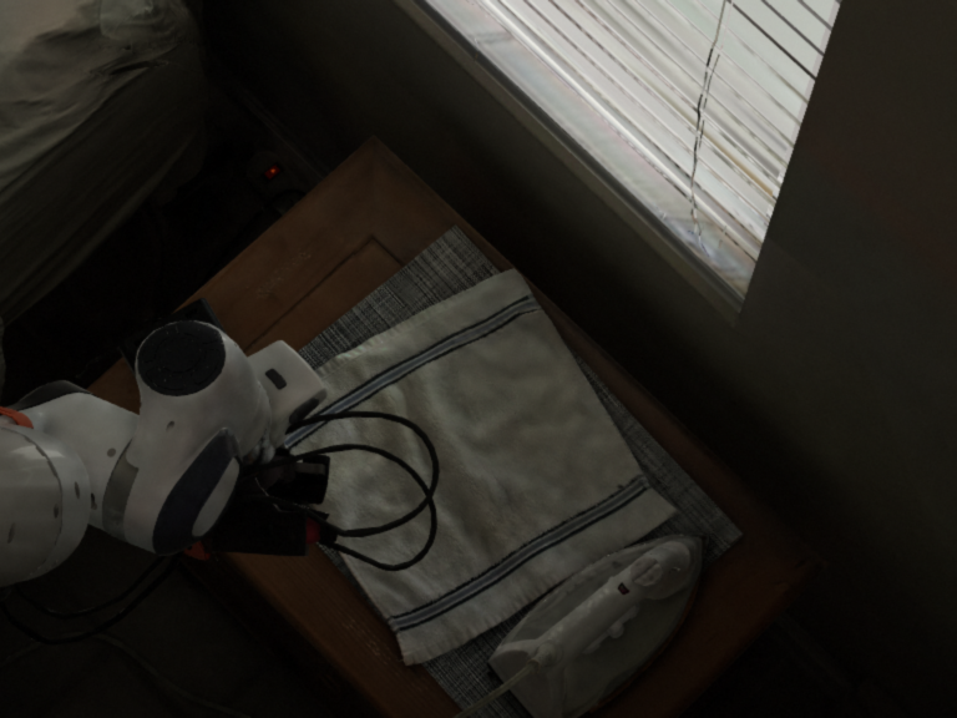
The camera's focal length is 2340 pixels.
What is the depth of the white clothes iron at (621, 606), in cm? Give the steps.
Physical size: about 24.6 cm
Edges: (521, 707), (694, 533)
Size in pixels = sqrt((694 - 521)^2 + (707 - 533)^2) = 245 px
Distance = focal length * physical size / size in pixels = 2340 * 24.6 / 245 = 235.0 cm
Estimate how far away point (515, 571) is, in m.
2.316
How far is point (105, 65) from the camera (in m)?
2.533
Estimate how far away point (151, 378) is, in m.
1.801
